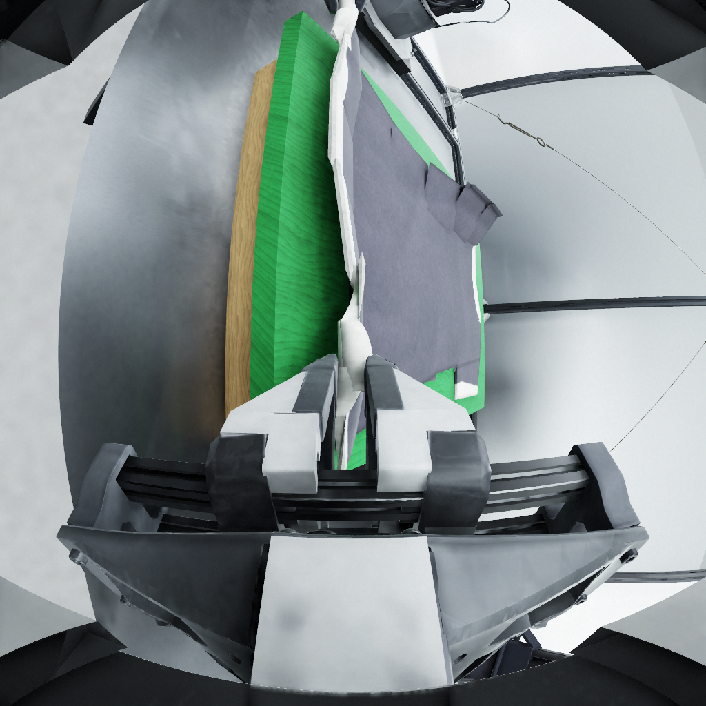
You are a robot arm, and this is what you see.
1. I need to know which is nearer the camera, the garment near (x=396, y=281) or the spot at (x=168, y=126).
The spot at (x=168, y=126).
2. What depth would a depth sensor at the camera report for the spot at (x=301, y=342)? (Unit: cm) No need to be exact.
Approximately 21cm.
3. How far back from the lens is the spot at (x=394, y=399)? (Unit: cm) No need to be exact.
Approximately 10cm.
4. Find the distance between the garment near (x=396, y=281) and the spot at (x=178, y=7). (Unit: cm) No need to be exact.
Approximately 31cm.
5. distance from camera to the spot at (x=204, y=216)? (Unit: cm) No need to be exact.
Approximately 23cm.
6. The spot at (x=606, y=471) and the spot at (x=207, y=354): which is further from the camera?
The spot at (x=207, y=354).
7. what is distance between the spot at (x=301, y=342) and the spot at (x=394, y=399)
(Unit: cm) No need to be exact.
Approximately 12cm.
